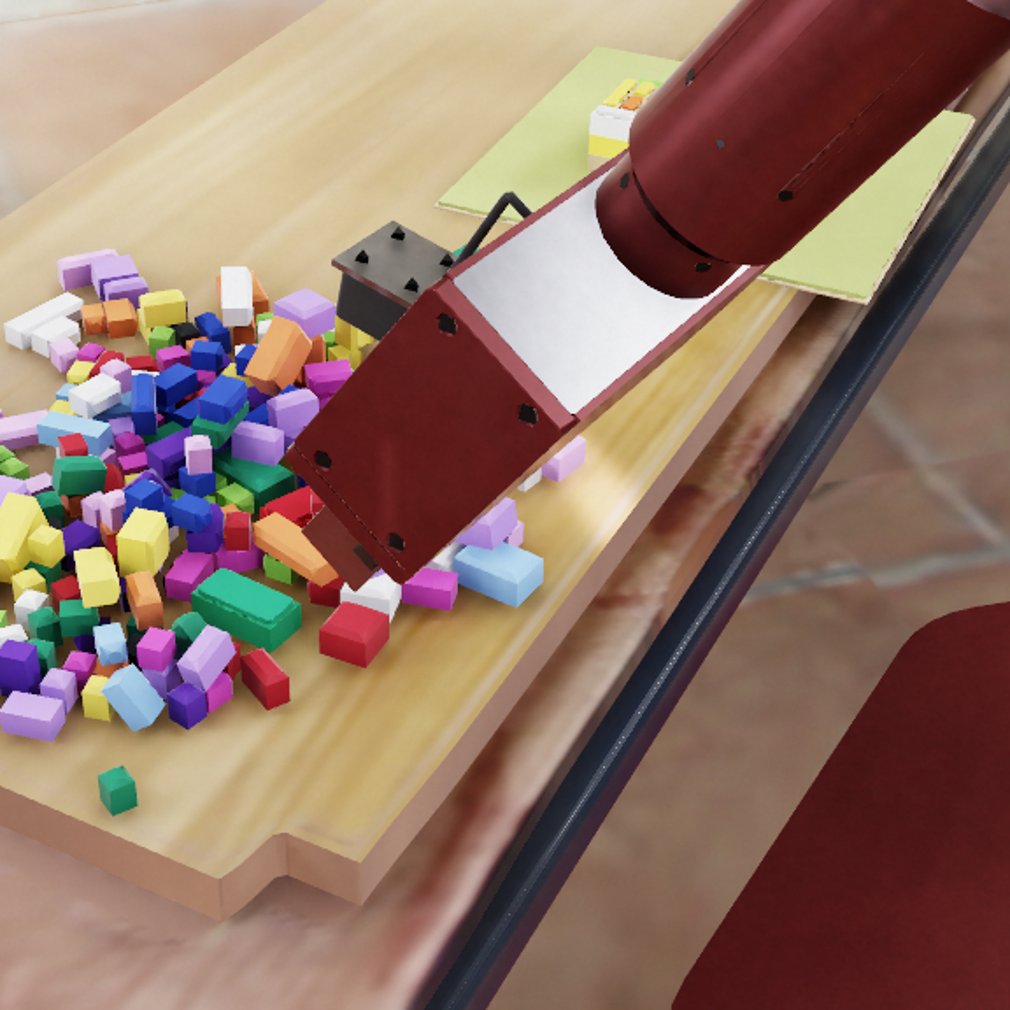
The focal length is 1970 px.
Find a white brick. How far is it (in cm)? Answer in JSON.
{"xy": [37, 318], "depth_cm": 76.4}
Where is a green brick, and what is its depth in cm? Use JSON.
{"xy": [230, 590], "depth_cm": 62.0}
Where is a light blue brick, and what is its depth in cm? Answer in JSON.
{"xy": [505, 583], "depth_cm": 62.8}
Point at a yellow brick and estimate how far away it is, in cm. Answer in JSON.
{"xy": [7, 535], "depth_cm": 63.3}
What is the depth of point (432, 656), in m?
0.61
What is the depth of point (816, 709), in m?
1.32
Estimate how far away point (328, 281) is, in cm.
80.5
